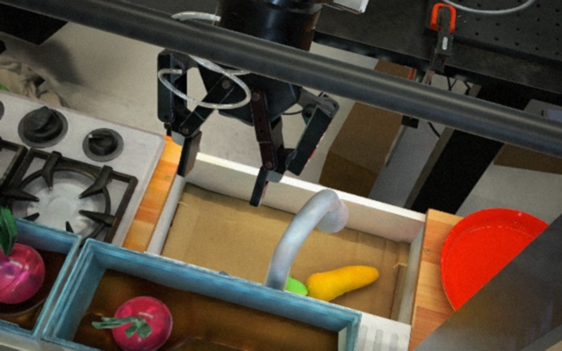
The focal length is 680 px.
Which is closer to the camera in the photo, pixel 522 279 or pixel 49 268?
pixel 522 279

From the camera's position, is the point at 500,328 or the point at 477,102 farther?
the point at 500,328

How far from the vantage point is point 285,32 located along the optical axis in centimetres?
46.7

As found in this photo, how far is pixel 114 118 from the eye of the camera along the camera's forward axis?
156.0 centimetres

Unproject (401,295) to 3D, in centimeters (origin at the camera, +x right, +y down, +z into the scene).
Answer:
(15.9, 15.8, 89.6)

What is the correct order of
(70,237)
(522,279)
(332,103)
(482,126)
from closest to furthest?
(482,126), (522,279), (332,103), (70,237)

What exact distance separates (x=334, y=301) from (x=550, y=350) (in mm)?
395

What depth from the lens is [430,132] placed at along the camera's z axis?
1.65 metres

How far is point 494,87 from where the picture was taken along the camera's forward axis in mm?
829

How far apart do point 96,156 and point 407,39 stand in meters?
0.41

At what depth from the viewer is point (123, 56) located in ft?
5.42

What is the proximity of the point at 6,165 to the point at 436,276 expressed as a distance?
21.19 inches

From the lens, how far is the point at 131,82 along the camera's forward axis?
1.62 metres

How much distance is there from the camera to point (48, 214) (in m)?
0.79

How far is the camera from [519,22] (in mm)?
850

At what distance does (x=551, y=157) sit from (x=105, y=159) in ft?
3.66

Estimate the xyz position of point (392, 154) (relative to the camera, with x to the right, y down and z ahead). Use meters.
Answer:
(0.157, -0.029, 0.958)
